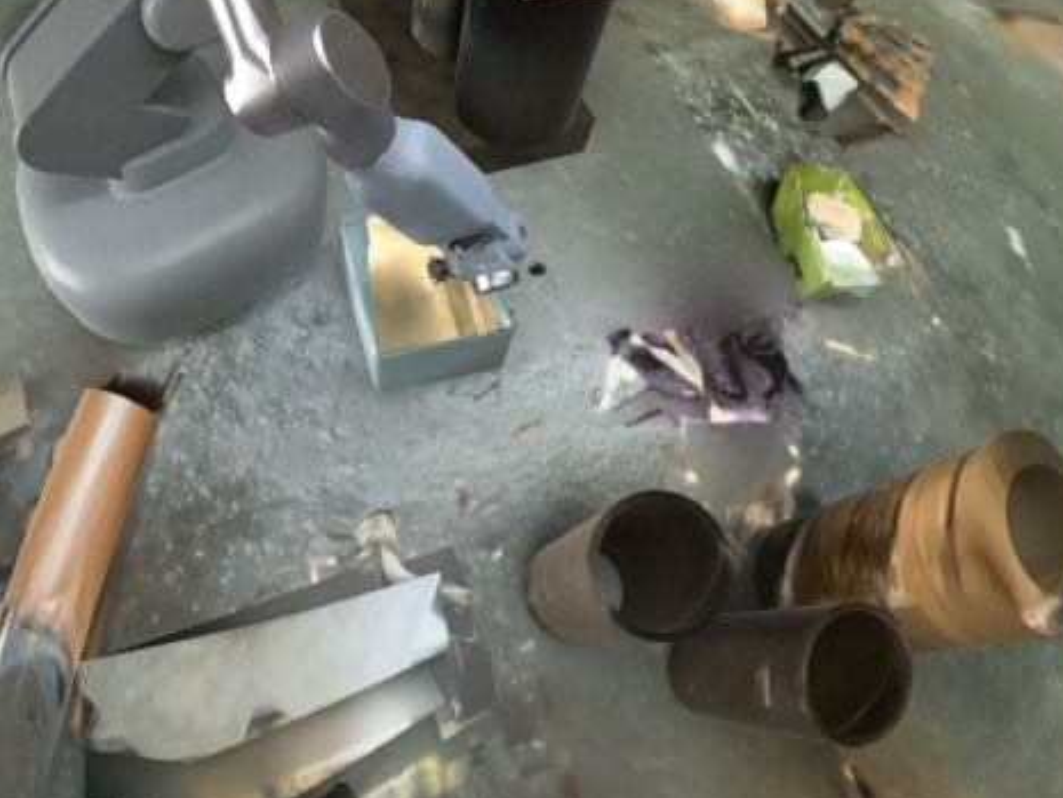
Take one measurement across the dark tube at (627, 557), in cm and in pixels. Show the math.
True size ≈ 17.0 cm
Edges: (625, 496), (631, 642)
Size in the image = √((631 − 625)² + (642 − 496)²) = 146 px
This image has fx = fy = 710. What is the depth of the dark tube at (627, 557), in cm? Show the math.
Depth = focal length × true size ÷ size in the image = 710 × 17.0 ÷ 146 = 82.7 cm
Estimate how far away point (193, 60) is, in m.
1.044
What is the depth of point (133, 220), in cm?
99.5
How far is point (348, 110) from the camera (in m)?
0.543
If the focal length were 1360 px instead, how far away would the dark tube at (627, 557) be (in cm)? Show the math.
Depth = focal length × true size ÷ size in the image = 1360 × 17.0 ÷ 146 = 158.4 cm
